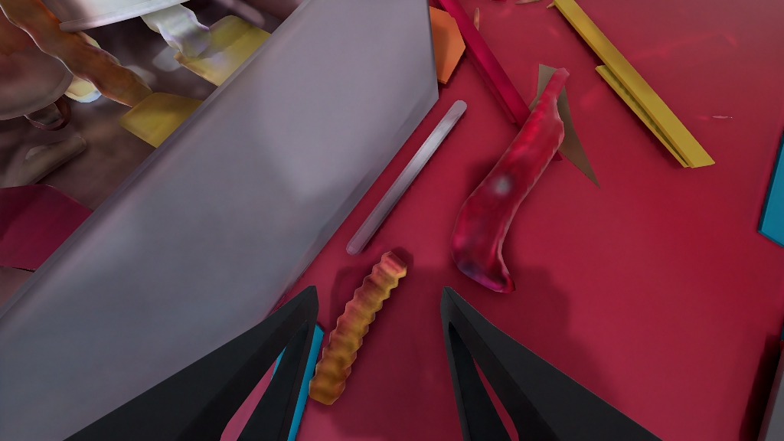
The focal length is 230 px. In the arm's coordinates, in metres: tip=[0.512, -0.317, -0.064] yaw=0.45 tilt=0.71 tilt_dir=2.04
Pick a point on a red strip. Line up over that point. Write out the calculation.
Red strip: at (468, 31)
Going straight down, the gripper lands at: (380, 295)
Gap right in the image ≈ 0.055 m
Gap up in the image ≈ 0.169 m
Image right, in the arm's axes = (cos(yaw), sin(yaw)) = (cos(0.45), sin(0.45)) = (0.900, 0.435)
Image up, in the arm's axes = (-sin(yaw), cos(yaw)) = (-0.435, 0.900)
Move = gap right · image right + gap up · image up = 0.055 · (0.900, 0.435) + 0.169 · (-0.435, 0.900) = (-0.024, 0.176) m
Goal = tip + move = (0.512, -0.317) + (-0.024, 0.176) = (0.488, -0.141) m
Length of the move = √((-0.024)² + 0.176²) = 0.178 m
Already lined up (within 0.02 m)? 0.178 ≥ 0.02, so no
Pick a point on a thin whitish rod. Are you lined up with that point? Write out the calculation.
Thin whitish rod: at (402, 183)
Going straight down, the gripper lands at: (380, 295)
Gap right in the image ≈ 0.011 m
Gap up in the image ≈ 0.059 m
Image right, in the arm's axes = (cos(yaw), sin(yaw)) = (cos(0.45), sin(0.45)) = (0.900, 0.435)
Image up, in the arm's axes = (-sin(yaw), cos(yaw)) = (-0.435, 0.900)
Move = gap right · image right + gap up · image up = 0.011 · (0.900, 0.435) + 0.059 · (-0.435, 0.900) = (-0.016, 0.058) m
Goal = tip + move = (0.512, -0.317) + (-0.016, 0.058) = (0.496, -0.259) m
Length of the move = √((-0.016)² + 0.058²) = 0.060 m
Lined up (within 0.02 m)? 0.060 ≥ 0.02, so no
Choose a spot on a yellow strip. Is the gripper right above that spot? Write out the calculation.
Yellow strip: at (643, 93)
Going straight down, the gripper lands at: (380, 295)
Gap right in the image ≈ 0.160 m
Gap up in the image ≈ 0.122 m
Image right, in the arm's axes = (cos(yaw), sin(yaw)) = (cos(0.45), sin(0.45)) = (0.900, 0.435)
Image up, in the arm's axes = (-sin(yaw), cos(yaw)) = (-0.435, 0.900)
Move = gap right · image right + gap up · image up = 0.160 · (0.900, 0.435) + 0.122 · (-0.435, 0.900) = (0.091, 0.179) m
Goal = tip + move = (0.512, -0.317) + (0.091, 0.179) = (0.603, -0.138) m
Length of the move = √(0.091² + 0.179²) = 0.201 m
Lined up (within 0.02 m)? 0.201 ≥ 0.02, so no
